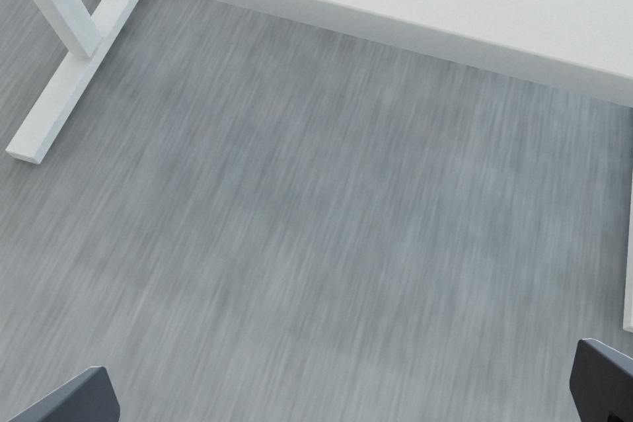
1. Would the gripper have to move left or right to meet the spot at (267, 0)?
left
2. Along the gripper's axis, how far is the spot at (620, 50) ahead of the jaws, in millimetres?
about 231 mm
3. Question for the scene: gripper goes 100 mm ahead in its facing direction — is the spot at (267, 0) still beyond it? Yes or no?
yes
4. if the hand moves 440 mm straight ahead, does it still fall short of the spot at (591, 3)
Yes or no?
no
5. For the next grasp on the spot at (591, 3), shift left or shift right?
right
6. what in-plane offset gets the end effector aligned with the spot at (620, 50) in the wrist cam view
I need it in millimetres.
177 mm to the right and 28 mm up
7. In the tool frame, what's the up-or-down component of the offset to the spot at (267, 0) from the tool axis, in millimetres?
53 mm up
